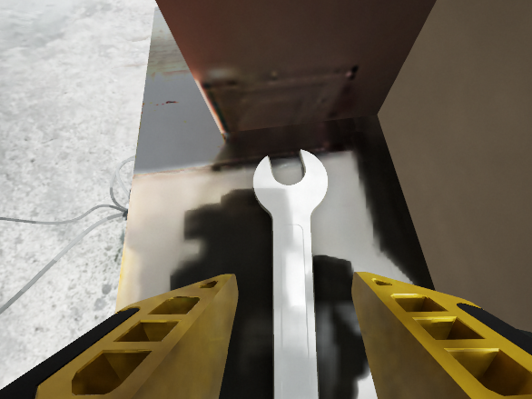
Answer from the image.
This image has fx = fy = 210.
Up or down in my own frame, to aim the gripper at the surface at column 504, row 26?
Up
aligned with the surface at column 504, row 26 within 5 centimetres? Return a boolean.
False
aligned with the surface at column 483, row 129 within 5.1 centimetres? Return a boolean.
False
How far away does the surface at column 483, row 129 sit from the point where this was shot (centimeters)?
8.5 centimetres
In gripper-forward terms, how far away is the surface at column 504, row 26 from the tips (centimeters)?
2.4 centimetres
